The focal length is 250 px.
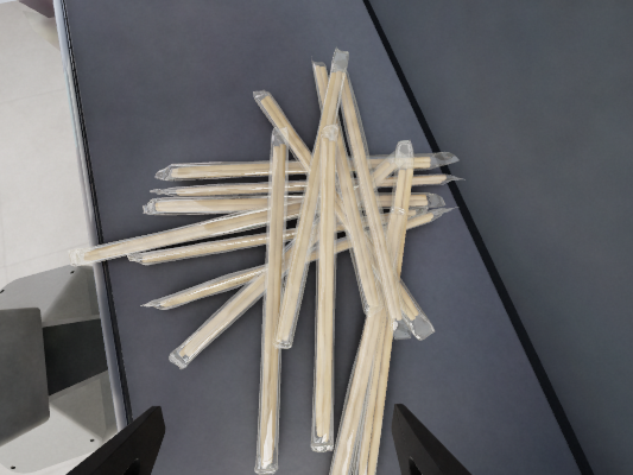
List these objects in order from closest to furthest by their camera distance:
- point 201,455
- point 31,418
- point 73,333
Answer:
point 201,455 < point 31,418 < point 73,333

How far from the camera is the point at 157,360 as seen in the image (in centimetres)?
17.6

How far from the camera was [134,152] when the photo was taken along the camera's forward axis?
0.207m

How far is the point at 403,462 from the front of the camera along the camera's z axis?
0.283ft

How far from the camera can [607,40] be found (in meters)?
0.123

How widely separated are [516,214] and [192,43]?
1.066 feet

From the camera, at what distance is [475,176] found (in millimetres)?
214

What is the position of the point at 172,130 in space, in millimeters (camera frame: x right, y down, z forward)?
(-133, -98, 215)

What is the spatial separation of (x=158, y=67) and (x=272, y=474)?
35.7 cm

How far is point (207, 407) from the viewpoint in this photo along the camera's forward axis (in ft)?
0.569

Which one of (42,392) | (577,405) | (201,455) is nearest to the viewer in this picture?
(201,455)

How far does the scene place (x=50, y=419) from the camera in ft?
1.669

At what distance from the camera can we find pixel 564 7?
0.133 metres

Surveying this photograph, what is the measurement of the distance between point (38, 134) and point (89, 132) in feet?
4.713

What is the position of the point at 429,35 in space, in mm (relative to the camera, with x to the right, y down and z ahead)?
(93, -170, 214)

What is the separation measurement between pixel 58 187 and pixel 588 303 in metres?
1.596

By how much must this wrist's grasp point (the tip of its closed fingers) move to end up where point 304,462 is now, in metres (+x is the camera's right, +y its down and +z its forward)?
(0.006, 0.090, 0.080)

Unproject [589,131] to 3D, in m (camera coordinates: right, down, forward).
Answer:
(0.141, -0.055, 0.139)

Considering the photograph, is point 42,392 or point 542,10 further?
point 42,392

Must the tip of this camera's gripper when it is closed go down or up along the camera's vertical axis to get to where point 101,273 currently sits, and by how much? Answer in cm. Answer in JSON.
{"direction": "up", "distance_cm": 4.1}

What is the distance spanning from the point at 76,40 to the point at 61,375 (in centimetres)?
47.3

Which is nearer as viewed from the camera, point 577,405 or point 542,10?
point 542,10

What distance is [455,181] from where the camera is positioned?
0.775 ft

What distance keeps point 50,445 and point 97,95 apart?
2.677ft

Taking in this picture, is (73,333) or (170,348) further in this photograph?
(73,333)

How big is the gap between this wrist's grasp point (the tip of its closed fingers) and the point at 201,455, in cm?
12.9

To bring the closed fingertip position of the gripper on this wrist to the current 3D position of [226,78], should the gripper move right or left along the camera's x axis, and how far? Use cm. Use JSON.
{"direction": "left", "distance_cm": 7.3}
